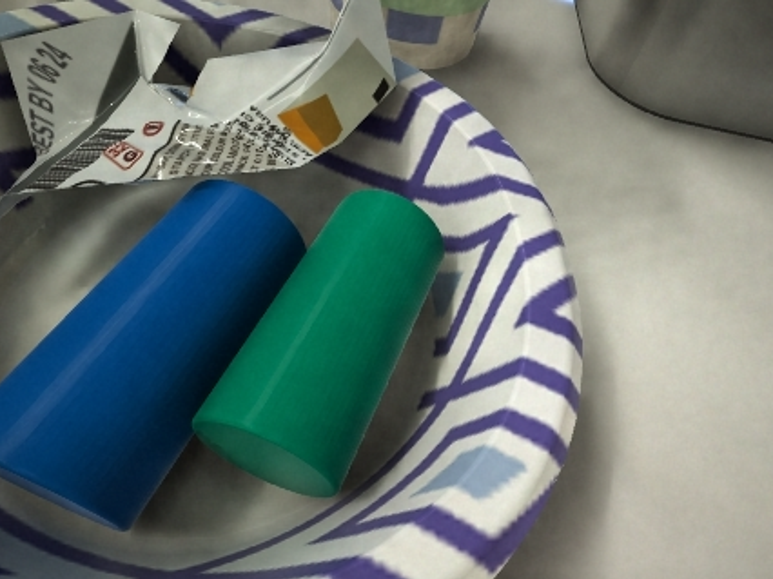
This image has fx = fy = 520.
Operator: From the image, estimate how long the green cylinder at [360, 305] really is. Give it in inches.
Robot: approx. 2.5 inches
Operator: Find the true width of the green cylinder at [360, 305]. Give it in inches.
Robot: approx. 1.1 inches
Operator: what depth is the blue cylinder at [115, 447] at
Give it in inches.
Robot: approx. 3.0 inches
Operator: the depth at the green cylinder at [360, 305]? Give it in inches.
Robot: approx. 3.8 inches
